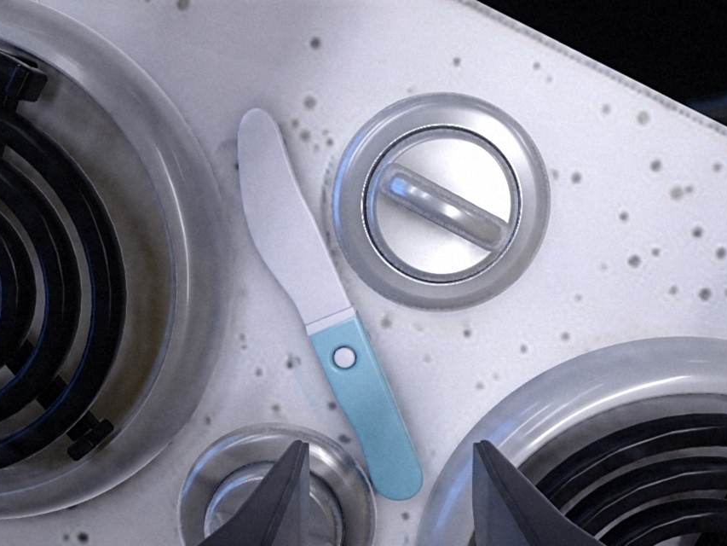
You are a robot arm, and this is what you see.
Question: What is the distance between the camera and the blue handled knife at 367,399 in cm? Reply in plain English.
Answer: Estimated at 16.3 centimeters.

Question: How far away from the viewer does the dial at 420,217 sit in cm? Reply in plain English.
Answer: It's about 15.0 centimeters away.

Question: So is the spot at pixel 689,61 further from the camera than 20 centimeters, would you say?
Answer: yes

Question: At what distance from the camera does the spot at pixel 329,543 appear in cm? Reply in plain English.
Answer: 16.3 centimeters from the camera.

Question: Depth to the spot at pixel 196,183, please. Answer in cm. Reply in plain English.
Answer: 15.4 centimeters, roughly.

